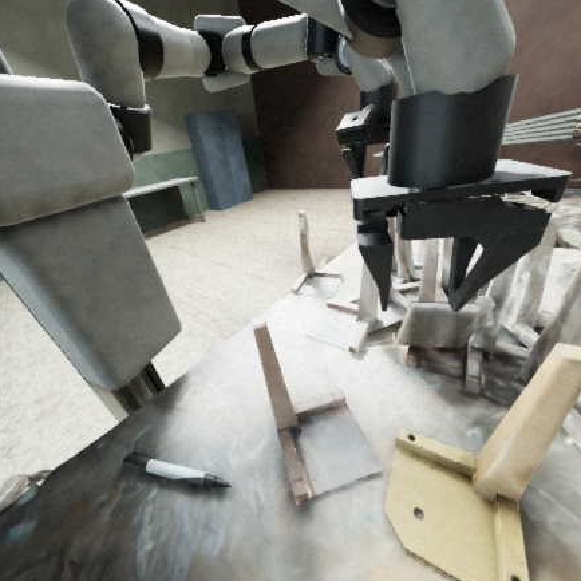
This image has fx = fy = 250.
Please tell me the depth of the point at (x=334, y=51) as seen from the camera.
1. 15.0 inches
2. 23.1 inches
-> 1. 15.0 inches
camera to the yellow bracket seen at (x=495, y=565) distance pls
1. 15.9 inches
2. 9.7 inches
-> 2. 9.7 inches
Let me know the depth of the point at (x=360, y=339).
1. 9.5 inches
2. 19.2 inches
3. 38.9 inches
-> 2. 19.2 inches
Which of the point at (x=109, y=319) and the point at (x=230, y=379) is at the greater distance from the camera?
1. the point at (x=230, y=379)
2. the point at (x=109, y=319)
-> 1. the point at (x=230, y=379)
